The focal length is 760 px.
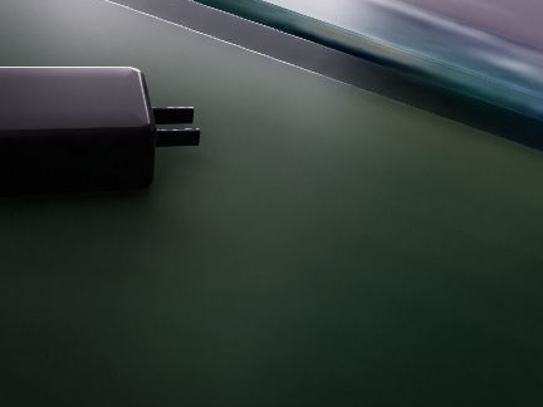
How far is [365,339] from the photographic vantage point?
0.226 metres

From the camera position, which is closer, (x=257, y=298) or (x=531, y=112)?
(x=257, y=298)

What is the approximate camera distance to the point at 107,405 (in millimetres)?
199

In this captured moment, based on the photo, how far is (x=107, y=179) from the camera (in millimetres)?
251

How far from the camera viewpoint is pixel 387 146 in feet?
0.986

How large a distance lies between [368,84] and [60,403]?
0.198 m

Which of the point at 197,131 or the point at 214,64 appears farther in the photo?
the point at 214,64

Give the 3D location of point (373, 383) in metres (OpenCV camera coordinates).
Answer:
(0.029, 0.051, 0.214)

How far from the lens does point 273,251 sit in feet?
0.814

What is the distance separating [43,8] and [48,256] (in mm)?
150

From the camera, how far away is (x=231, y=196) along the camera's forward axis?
26.5cm

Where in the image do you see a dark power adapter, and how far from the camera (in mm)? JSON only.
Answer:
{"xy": [104, 116], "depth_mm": 245}

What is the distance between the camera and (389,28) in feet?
1.170

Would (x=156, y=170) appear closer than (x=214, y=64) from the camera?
Yes

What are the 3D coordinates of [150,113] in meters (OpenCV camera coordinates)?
(-0.039, -0.029, 0.250)

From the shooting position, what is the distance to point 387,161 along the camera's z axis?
0.293m

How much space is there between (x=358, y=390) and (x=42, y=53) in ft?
0.625
